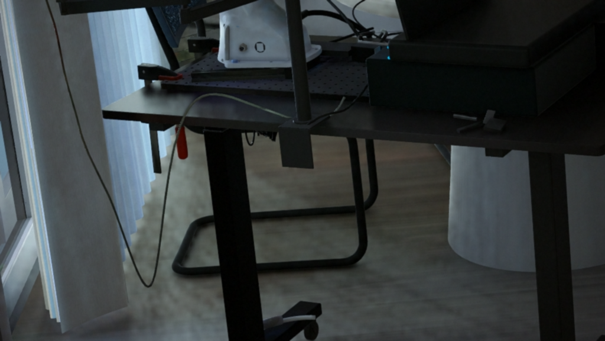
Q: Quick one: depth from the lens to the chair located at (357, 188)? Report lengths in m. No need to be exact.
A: About 4.9m
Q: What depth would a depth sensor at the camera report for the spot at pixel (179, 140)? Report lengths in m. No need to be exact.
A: About 4.0m
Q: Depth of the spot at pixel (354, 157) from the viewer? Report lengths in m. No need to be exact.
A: About 4.9m
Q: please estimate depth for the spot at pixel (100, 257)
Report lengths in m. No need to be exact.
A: About 4.7m
